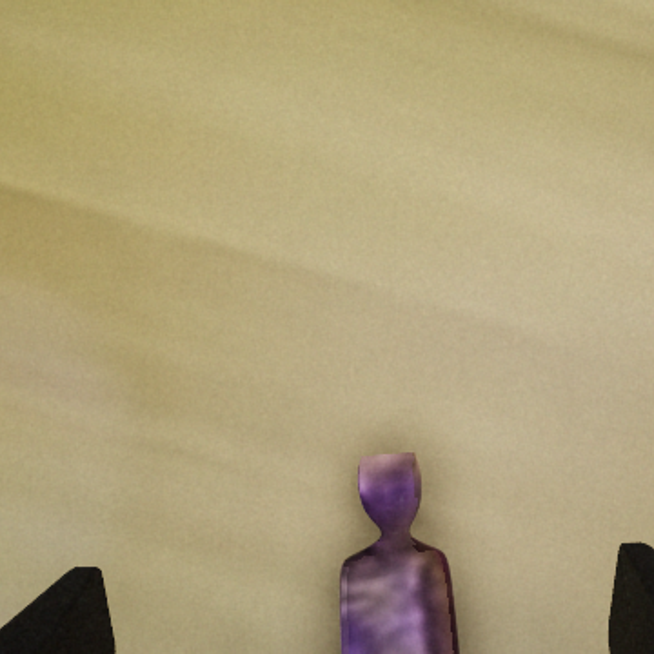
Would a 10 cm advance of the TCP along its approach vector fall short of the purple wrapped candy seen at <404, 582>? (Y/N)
N
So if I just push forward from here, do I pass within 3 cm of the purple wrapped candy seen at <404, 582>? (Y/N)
N
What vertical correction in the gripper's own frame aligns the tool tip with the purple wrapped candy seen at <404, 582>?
down: 6.7 cm
